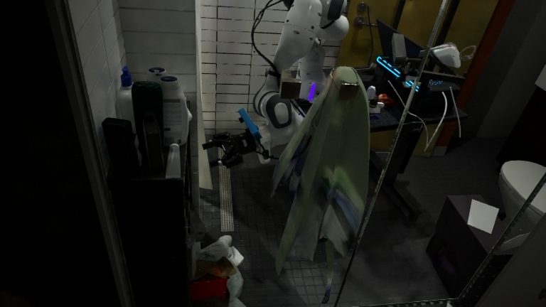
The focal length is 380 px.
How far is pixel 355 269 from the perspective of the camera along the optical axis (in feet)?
6.666

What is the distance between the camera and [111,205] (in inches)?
42.99

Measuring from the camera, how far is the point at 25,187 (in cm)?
157.8

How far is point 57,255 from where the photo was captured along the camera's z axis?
1.851 meters

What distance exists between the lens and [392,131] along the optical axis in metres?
2.830

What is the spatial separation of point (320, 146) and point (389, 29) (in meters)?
0.931

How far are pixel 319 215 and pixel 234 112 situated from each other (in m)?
1.503

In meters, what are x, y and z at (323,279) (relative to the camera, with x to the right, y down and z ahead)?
(0.262, 0.651, 1.961)

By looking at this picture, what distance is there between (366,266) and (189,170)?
1.126 meters

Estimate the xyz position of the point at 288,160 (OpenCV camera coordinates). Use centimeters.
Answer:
(4.5, 2.2, 112.5)

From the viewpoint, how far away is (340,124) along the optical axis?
112.6 centimetres

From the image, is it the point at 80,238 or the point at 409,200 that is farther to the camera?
the point at 409,200

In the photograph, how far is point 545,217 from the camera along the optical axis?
4.512ft

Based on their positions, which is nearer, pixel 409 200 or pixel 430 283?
pixel 430 283

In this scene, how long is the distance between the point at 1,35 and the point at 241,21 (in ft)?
4.624

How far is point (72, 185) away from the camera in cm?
160.3

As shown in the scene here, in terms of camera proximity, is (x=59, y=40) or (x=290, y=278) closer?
(x=59, y=40)
